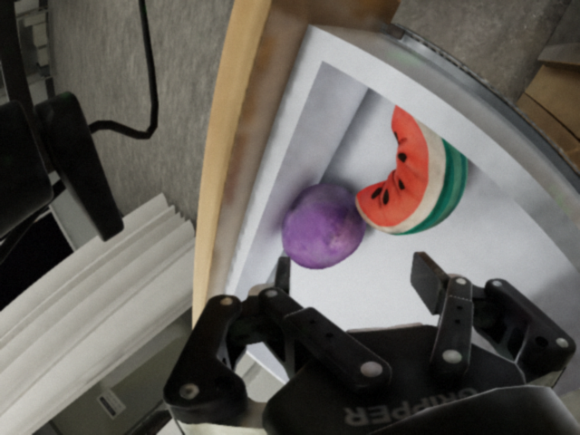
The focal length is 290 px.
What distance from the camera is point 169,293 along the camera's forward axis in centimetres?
169.6

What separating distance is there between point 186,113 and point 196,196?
1.913ft

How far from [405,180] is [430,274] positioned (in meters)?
0.062

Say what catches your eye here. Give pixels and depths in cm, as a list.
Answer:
- purple toy [314,224]: 21.7 cm

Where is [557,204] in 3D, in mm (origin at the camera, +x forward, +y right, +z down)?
(79, 108, -5)

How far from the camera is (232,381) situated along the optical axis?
71mm

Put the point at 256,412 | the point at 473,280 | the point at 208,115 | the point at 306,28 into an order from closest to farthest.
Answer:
the point at 256,412 < the point at 306,28 < the point at 473,280 < the point at 208,115

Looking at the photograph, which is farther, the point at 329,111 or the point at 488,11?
the point at 488,11

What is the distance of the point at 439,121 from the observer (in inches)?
3.85

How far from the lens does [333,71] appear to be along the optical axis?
0.130m

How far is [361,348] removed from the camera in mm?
76

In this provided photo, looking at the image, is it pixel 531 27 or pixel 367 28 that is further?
pixel 531 27

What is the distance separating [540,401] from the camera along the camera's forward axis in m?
0.029

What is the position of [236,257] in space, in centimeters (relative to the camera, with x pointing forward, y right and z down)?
(24.4, -4.6, 3.5)

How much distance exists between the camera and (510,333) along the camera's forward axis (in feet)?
0.291

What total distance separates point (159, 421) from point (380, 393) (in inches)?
30.38

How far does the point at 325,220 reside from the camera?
21.5 cm

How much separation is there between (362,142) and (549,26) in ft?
2.660
